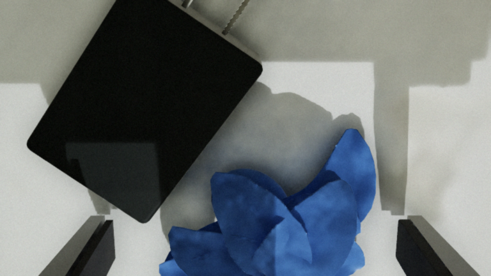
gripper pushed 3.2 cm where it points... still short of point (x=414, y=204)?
No
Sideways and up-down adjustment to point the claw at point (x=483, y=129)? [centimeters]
Right: 6.9 cm, up: 3.0 cm
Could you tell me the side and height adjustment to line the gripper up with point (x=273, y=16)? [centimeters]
Right: 0.5 cm, up: 6.3 cm
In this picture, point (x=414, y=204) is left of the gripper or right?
Right
